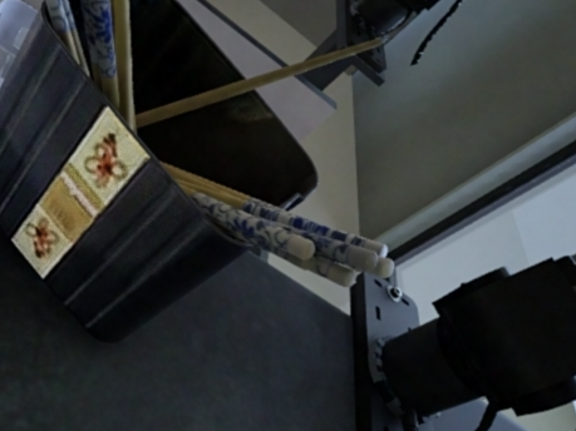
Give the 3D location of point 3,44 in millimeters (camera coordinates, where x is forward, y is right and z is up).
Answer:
(656, -344, 209)

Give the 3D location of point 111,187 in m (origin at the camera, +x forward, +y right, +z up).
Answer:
(0.259, -0.082, 0.013)

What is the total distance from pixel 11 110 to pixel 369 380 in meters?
0.32

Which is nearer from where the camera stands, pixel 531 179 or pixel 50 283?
pixel 50 283

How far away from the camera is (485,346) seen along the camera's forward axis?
15.26 inches

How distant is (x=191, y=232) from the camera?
0.828 feet

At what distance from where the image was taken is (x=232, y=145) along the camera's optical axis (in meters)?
0.36

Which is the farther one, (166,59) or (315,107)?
(315,107)

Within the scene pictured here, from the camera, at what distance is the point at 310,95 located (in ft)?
2.76

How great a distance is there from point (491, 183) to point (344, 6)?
1275mm

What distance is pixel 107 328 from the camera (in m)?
0.30

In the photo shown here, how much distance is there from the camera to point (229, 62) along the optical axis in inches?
13.30

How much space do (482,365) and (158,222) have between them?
0.798ft

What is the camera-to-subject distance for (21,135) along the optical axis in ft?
0.89

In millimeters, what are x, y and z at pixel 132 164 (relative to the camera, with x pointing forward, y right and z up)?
(249, -69, 23)

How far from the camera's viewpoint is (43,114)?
0.855ft

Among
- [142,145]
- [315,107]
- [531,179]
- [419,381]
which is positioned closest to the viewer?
[142,145]

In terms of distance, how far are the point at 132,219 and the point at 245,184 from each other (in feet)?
0.36

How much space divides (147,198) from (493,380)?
25.7 cm

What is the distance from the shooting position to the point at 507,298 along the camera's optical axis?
383 millimetres

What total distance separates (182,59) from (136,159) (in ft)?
0.40

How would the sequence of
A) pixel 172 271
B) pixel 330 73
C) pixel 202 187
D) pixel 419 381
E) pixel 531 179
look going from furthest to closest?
pixel 531 179 > pixel 330 73 > pixel 419 381 > pixel 202 187 > pixel 172 271

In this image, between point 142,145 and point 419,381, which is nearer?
point 142,145
